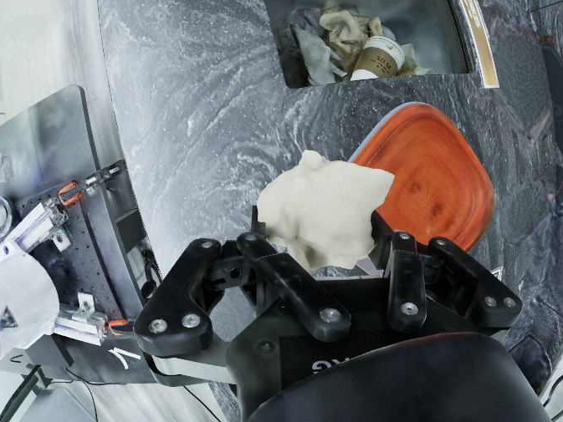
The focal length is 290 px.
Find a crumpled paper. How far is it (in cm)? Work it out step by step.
Pixel: (321, 199)
Endpoints: (257, 198), (372, 230)
Size in pixels = √((372 - 257)² + (230 - 198)²) = 119 px
Actual size ≈ 6.2 cm
Depth = focal length × actual size / size in pixels = 290 × 6.2 / 119 = 15.1 cm
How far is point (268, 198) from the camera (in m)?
0.146
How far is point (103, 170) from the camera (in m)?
0.376
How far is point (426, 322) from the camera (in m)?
0.077
